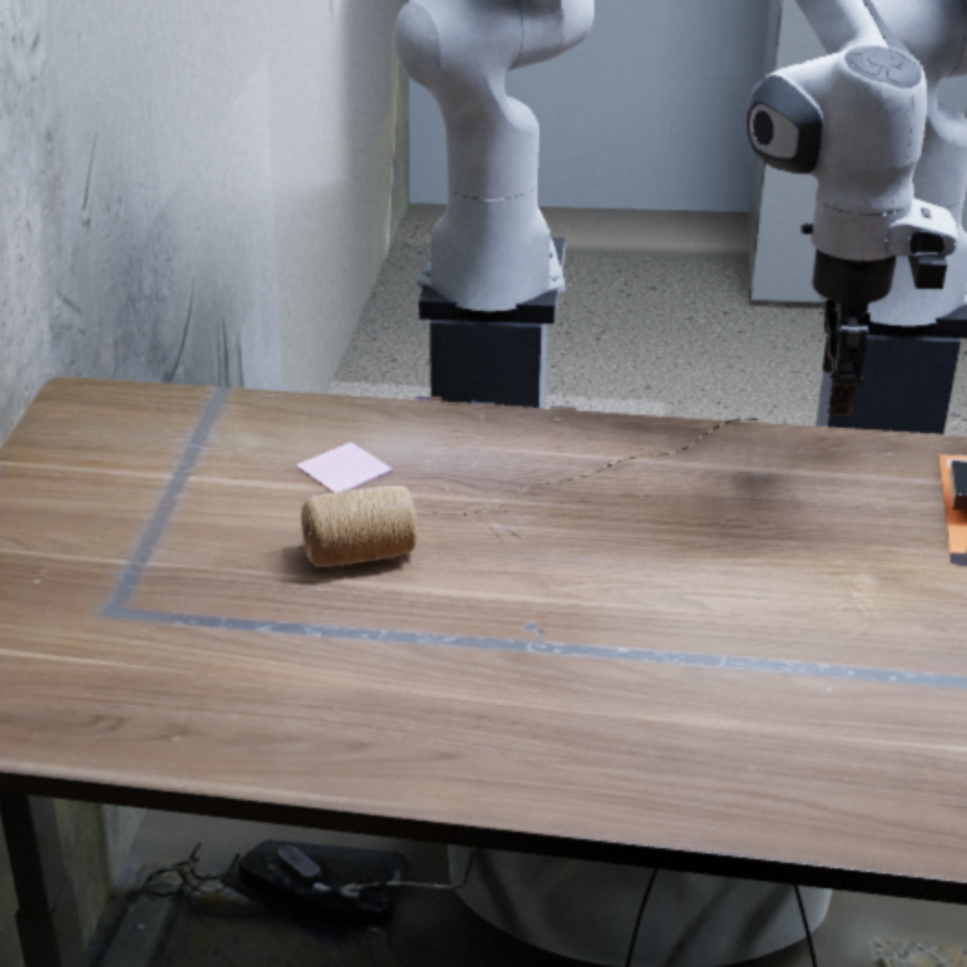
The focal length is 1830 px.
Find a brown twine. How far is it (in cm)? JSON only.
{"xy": [370, 529], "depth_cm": 183.9}
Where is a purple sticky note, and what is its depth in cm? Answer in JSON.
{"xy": [339, 465], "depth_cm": 203.4}
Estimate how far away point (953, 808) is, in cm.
154.4
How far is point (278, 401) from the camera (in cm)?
216.4
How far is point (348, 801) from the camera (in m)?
1.591
